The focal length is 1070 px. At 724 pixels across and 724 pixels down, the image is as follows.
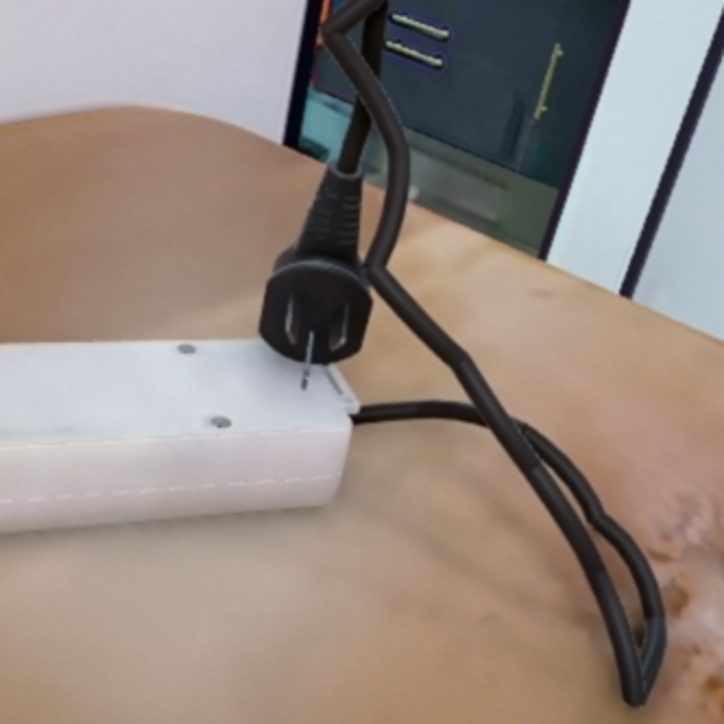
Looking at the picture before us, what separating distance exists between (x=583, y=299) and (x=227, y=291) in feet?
0.589

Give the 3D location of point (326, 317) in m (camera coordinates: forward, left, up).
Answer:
(0.328, 0.011, 0.014)

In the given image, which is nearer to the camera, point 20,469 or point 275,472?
point 20,469

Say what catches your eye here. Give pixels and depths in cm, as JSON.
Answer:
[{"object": "black cord", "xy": [297, 312], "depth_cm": 31.9}, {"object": "white power strip", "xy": [251, 415], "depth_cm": 31.4}]

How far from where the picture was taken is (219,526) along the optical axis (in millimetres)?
316

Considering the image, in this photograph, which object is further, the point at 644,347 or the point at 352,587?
the point at 644,347

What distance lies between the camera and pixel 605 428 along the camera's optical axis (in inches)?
16.40

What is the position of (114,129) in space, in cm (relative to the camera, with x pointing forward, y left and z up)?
(59.8, 13.9, 13.0)

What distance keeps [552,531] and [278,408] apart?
0.333ft

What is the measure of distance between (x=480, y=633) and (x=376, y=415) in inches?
3.20

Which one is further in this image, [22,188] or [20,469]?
[22,188]

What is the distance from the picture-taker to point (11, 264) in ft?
1.419

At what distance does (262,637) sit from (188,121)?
1.395 feet

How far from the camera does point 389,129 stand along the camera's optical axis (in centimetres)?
28.5

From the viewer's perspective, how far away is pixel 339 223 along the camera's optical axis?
31.6 centimetres

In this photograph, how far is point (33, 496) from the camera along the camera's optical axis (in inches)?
11.35

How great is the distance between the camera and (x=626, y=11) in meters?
1.607

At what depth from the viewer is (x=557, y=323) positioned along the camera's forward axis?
49.3cm
